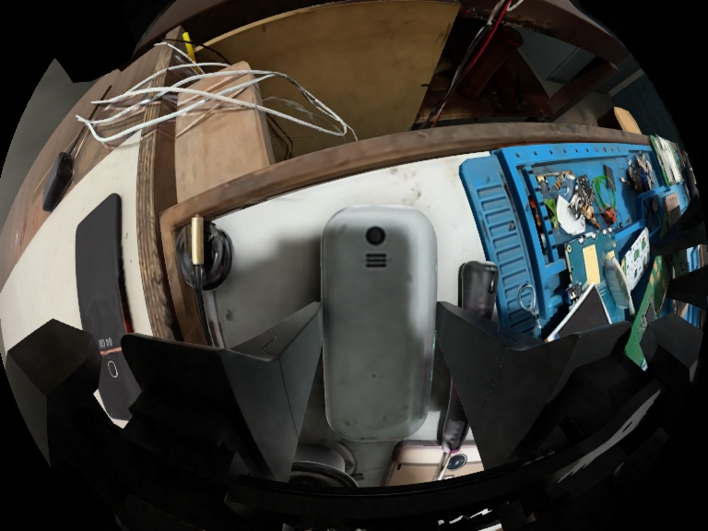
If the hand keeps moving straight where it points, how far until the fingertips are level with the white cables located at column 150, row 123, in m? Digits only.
0.035
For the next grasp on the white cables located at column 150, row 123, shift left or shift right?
left
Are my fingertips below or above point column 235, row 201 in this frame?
below
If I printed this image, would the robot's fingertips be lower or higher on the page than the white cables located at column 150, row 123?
lower
